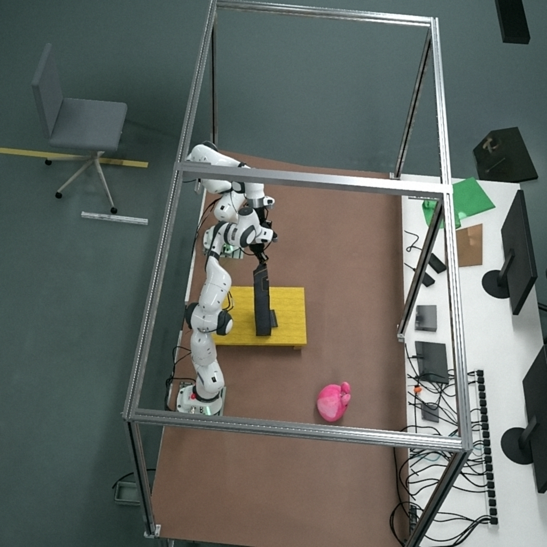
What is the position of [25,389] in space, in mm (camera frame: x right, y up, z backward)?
(-1497, -698, -5033)

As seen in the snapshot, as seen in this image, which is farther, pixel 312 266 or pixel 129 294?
pixel 129 294

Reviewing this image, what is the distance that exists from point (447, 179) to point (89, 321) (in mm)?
2688

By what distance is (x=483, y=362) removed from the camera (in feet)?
14.590

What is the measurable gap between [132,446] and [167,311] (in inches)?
94.92

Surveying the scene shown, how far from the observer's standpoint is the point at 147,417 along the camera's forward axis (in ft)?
9.388

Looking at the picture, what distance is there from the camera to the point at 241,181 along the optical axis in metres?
3.592

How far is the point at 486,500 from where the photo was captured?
3956 millimetres

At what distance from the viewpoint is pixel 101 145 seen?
561.2 cm

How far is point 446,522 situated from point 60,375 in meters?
2.486

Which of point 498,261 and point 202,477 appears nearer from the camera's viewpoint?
point 202,477

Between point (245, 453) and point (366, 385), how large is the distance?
732 mm

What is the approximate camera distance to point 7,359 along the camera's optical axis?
16.896ft

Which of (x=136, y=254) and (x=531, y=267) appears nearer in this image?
(x=531, y=267)

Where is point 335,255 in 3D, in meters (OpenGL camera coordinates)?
(0.357, 0.106, -4.819)

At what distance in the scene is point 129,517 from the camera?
4.594 m

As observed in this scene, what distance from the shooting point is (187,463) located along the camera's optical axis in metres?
4.008
